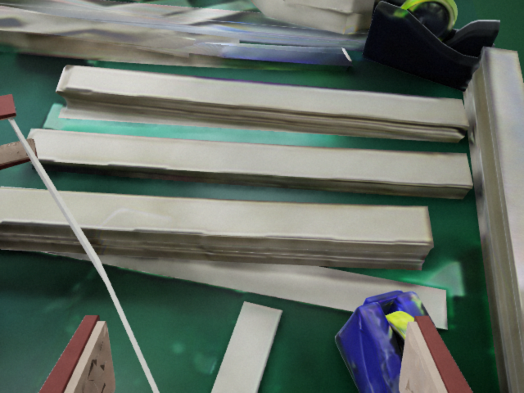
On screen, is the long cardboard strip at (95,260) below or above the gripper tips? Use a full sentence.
The long cardboard strip at (95,260) appears above the gripper tips in the image.
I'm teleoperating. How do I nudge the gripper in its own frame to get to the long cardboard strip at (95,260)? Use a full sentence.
The hand-frame displacement from the fingertips to the long cardboard strip at (95,260) is 11.6cm to the left, 9.5cm down and 20.6cm forward.
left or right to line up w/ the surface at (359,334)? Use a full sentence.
The surface at (359,334) is positioned to the gripper's right.
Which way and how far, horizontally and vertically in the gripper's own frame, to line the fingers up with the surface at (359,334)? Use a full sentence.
To line the gripper up with the surface at (359,334) in its own frame, it should move 10.2cm to the right and 25.3cm down.
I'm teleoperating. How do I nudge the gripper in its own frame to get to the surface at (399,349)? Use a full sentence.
In the end effector's own frame, reaching the surface at (399,349) takes a move of 14.3cm to the right, 26.4cm down and 31.4cm forward.
